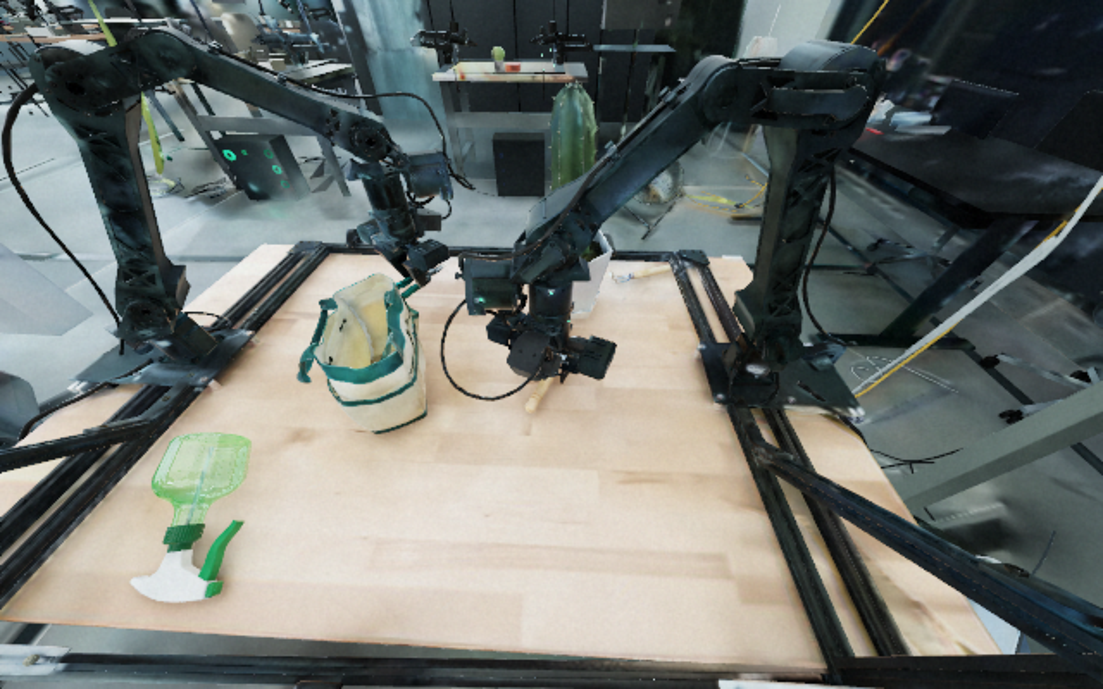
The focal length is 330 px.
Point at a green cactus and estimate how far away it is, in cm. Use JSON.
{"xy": [569, 142], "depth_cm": 46.7}
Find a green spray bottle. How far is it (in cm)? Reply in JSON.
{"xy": [176, 483], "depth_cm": 36.9}
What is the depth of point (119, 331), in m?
0.46
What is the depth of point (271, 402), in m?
0.53
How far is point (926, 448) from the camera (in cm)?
140.2
